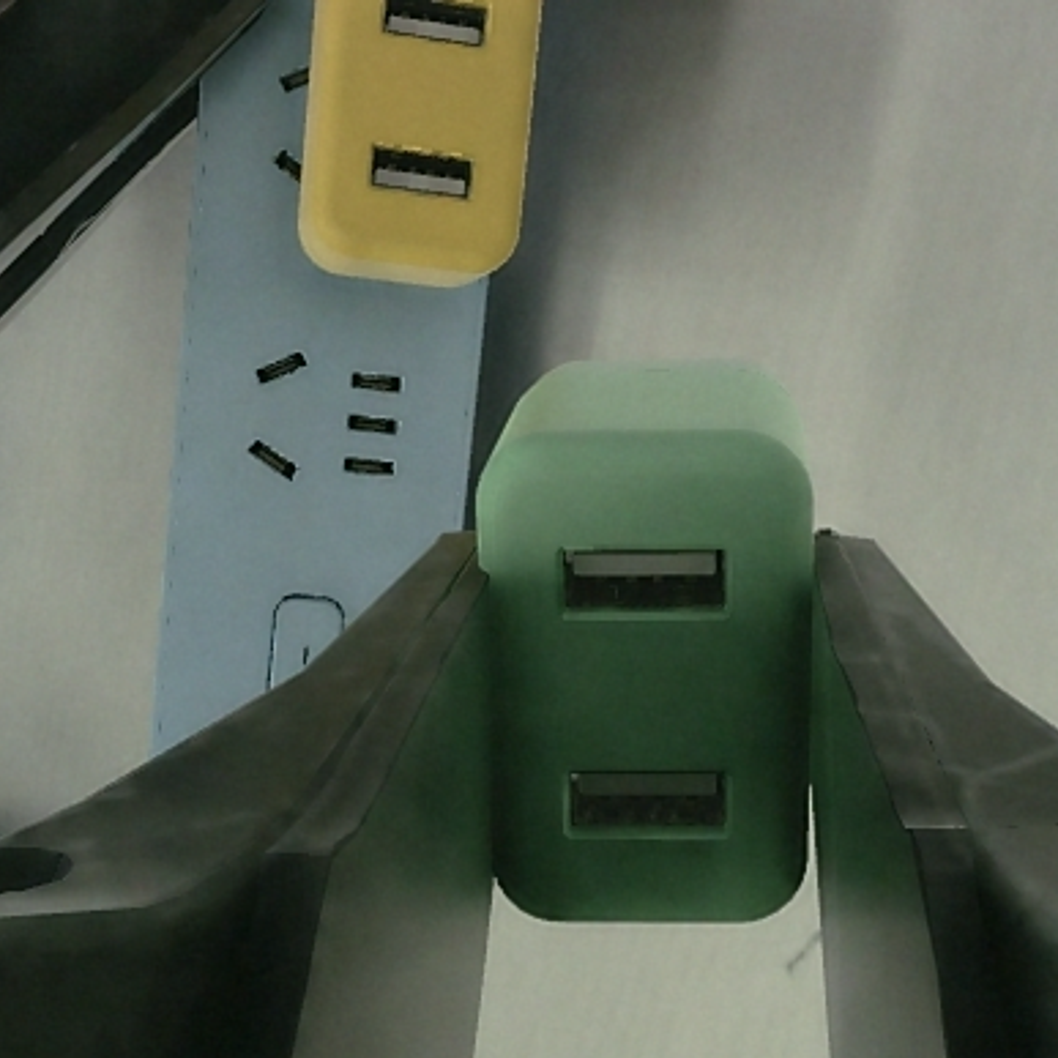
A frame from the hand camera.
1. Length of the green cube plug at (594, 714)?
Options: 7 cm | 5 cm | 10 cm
5 cm
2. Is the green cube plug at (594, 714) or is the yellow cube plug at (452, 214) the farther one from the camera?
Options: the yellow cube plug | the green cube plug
the yellow cube plug
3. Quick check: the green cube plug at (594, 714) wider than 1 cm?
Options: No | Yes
Yes
